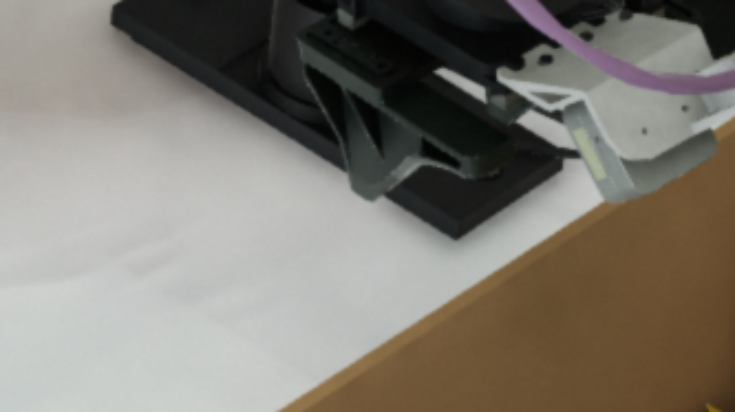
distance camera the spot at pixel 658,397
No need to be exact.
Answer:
7 feet.
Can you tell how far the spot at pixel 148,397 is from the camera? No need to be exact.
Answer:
7 feet.
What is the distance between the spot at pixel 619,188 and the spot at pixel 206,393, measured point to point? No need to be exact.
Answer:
1 foot.
